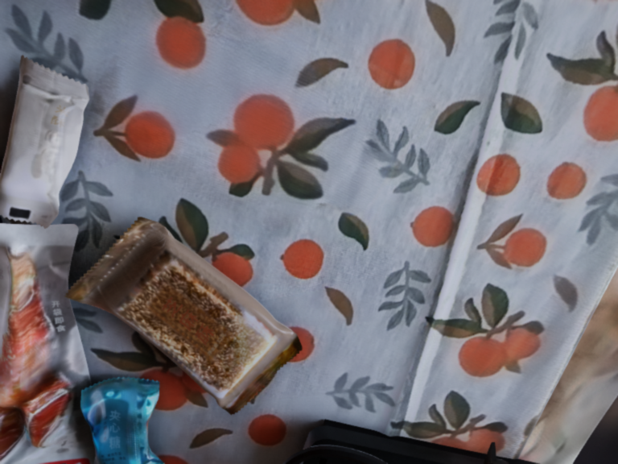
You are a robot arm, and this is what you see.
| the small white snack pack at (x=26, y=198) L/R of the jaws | Left |
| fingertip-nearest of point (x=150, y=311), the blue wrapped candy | Point (x=150, y=311) |
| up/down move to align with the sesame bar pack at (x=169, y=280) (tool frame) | Down: 1.7 centimeters |
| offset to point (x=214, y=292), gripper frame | Left: 3.8 centimeters, down: 2.4 centimeters and forward: 11.6 centimeters |
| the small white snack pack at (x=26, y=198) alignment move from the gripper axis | Left: 11.8 centimeters and up: 2.1 centimeters |
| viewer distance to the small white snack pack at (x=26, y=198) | 19.5 centimeters |
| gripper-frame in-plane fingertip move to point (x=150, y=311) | Left: 6.8 centimeters and down: 3.2 centimeters |
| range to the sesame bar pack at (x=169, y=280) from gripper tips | 13.0 centimeters |
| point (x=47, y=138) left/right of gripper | Left |
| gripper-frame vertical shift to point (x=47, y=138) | Up: 4.7 centimeters |
